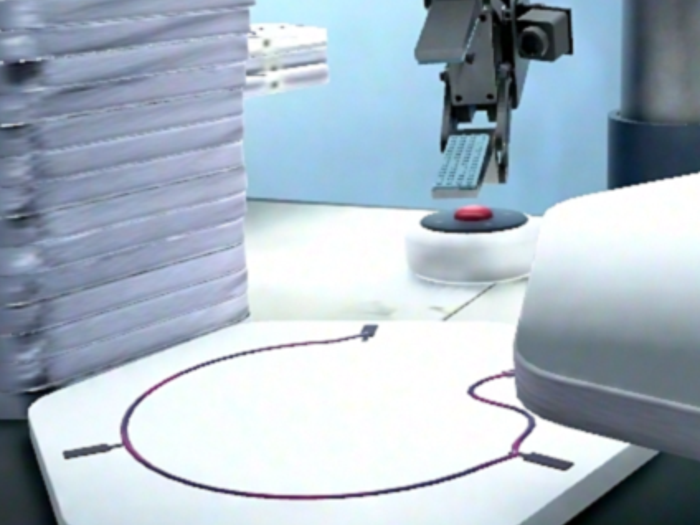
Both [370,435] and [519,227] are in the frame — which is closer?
[370,435]

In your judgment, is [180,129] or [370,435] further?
[180,129]

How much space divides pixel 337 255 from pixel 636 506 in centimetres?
40.8

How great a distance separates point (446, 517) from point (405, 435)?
0.073 m

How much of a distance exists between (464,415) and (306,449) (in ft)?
0.227

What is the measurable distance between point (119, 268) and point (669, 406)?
1.186 feet

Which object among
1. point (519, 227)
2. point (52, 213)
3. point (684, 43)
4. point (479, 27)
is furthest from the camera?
point (684, 43)

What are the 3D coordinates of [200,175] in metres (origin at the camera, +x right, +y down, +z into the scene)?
(-0.074, -0.043, 0.600)

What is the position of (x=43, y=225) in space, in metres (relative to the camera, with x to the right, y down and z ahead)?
(-0.135, -0.016, 0.533)

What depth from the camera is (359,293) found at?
72.2 centimetres

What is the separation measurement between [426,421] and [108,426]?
0.131 m

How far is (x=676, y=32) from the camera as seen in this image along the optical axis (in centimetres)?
93.3

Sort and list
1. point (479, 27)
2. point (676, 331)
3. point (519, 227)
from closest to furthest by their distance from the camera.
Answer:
point (676, 331), point (479, 27), point (519, 227)

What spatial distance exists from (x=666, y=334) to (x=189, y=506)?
0.196 metres

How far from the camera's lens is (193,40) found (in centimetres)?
58.7

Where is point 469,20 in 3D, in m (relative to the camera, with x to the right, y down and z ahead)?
(0.059, -0.120, 0.605)

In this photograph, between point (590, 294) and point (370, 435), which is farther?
point (370, 435)

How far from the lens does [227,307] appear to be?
2.042 feet

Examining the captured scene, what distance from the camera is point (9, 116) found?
52.3cm

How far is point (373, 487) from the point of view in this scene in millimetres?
427

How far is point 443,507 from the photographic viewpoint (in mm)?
410

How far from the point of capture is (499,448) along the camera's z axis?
456 millimetres

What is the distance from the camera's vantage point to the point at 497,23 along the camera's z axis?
67.6 cm
